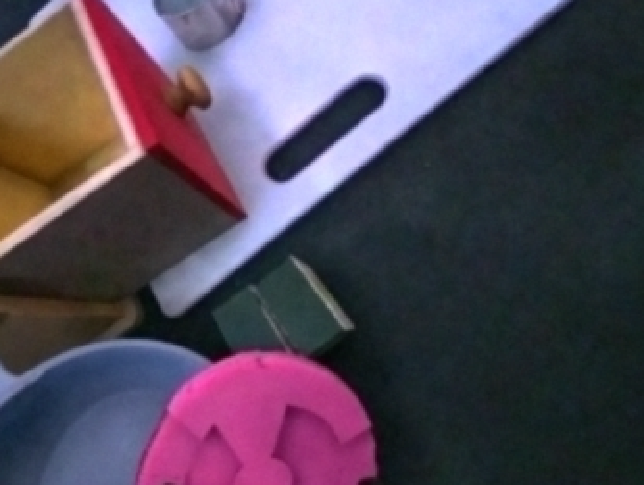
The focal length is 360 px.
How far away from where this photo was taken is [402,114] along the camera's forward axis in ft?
0.629

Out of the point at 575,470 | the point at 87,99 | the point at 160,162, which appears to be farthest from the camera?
the point at 87,99

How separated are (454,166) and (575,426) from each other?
11.0 centimetres

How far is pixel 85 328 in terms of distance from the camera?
7.07 inches

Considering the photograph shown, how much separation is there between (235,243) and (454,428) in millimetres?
126

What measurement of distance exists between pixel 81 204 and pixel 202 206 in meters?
0.055

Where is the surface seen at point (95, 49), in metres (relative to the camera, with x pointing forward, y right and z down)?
(0.125, -0.099, -0.085)

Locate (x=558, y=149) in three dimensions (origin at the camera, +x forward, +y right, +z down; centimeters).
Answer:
(18.1, 10.0, -4.7)

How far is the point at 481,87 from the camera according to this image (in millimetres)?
192

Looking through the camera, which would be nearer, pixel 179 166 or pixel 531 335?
pixel 179 166

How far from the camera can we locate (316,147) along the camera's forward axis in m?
0.203

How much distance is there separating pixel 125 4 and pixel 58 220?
10.26 inches

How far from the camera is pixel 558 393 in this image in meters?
0.166

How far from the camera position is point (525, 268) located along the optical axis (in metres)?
0.175

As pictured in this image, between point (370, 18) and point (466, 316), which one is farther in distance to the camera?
point (370, 18)

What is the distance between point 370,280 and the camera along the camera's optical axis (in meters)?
0.185

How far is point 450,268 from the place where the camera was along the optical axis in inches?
7.09
